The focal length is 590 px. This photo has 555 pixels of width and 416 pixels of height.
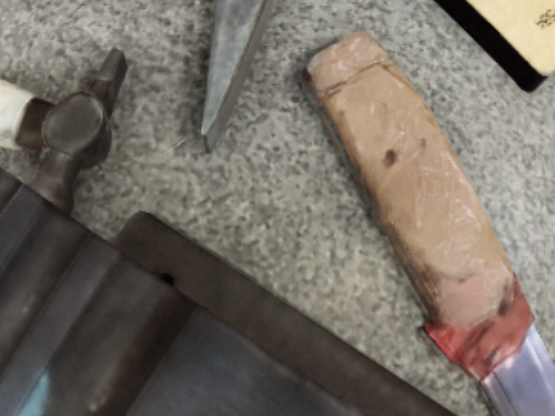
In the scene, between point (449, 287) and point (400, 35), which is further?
point (400, 35)

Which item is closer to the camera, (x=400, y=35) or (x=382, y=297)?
(x=382, y=297)

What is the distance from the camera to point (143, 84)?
237 mm

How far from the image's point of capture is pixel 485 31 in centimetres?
23.7

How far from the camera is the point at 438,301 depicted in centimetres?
20.5

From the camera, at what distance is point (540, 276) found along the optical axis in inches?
8.78

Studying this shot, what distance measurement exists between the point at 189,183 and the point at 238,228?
0.027 m

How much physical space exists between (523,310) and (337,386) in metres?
0.076

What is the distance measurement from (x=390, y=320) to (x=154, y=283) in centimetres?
12.7

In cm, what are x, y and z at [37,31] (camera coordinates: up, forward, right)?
(8.2, 24.3, -10.7)

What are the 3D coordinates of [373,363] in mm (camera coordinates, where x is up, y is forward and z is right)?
(-56, 206, 35)

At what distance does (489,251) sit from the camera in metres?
0.208

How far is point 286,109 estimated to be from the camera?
0.236m

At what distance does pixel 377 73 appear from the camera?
222 millimetres

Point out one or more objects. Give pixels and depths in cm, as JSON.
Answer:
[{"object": "knife", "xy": [451, 255], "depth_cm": 20.6}]

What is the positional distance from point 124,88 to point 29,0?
7.1 centimetres

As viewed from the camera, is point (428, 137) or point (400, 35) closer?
point (428, 137)

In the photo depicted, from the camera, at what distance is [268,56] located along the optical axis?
24.2 cm
